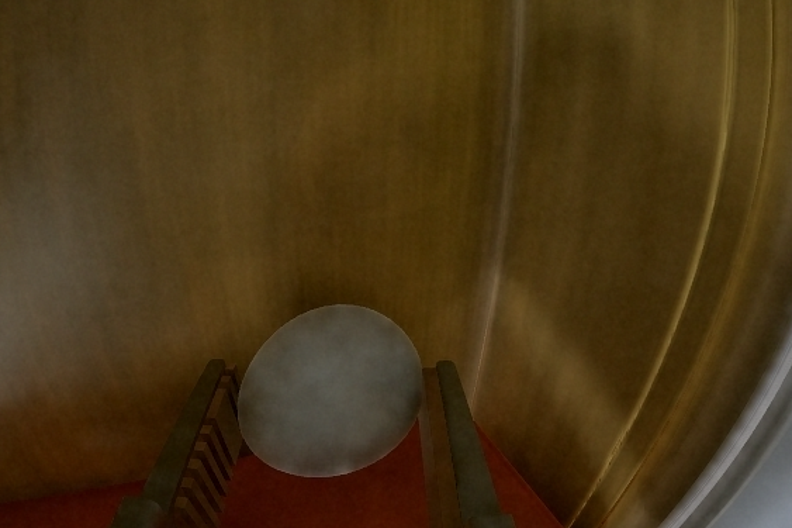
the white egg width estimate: 3.8 centimetres
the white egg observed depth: 7.1 centimetres
